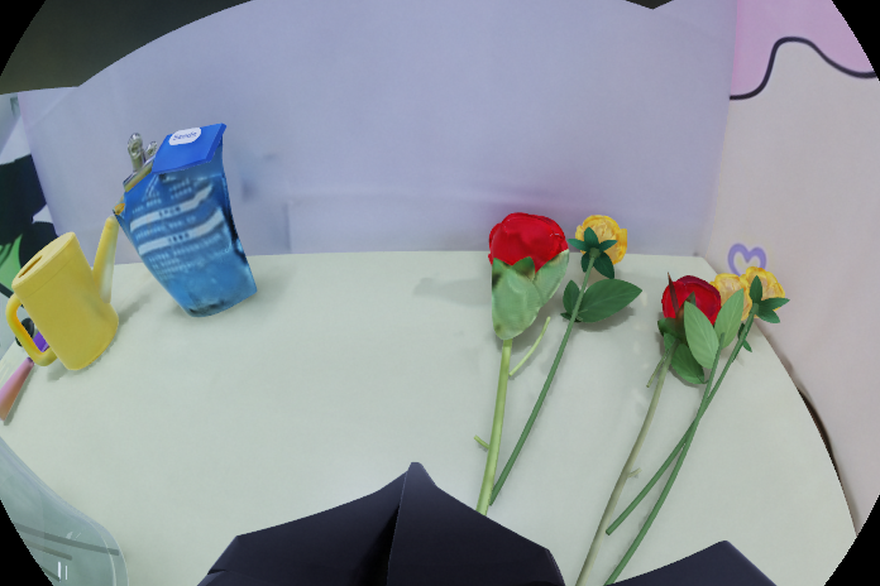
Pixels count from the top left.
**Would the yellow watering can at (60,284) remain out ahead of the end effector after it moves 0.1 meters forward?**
no

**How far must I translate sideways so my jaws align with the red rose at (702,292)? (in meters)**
About 0.211 meters right.

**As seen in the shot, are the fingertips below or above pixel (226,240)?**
In the shot, the fingertips are below pixel (226,240).

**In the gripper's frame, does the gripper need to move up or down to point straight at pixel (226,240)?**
In the end effector's frame, pointing straight at pixel (226,240) requires the gripper to move up.

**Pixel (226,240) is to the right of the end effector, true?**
no

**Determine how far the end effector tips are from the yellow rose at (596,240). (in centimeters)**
About 23.5 centimeters from the yellow rose at (596,240).

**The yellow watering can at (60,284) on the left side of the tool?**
yes

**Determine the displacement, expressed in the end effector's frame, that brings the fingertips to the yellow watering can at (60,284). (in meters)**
It's 0.338 meters left, 0.065 meters up and 0.068 meters forward in the gripper's frame.

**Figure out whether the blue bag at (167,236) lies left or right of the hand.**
Should be left.

